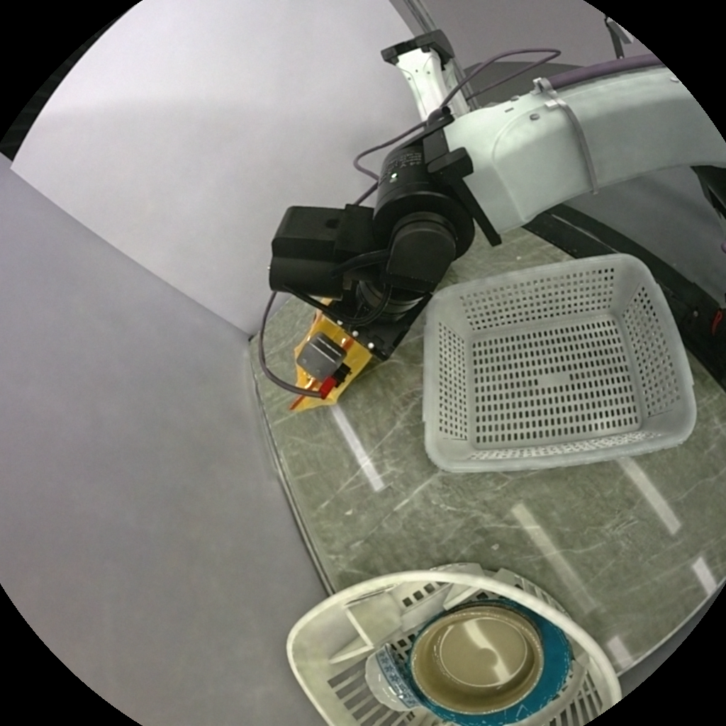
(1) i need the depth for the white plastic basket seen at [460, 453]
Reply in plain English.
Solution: Roughly 0.357 metres from the viewpoint.
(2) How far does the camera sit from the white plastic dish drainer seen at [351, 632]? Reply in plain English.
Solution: 0.325 metres from the camera.
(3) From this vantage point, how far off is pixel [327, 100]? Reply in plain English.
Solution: The depth is 0.521 metres.
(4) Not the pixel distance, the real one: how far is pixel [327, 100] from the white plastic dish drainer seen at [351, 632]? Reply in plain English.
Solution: Approximately 1.107 metres.
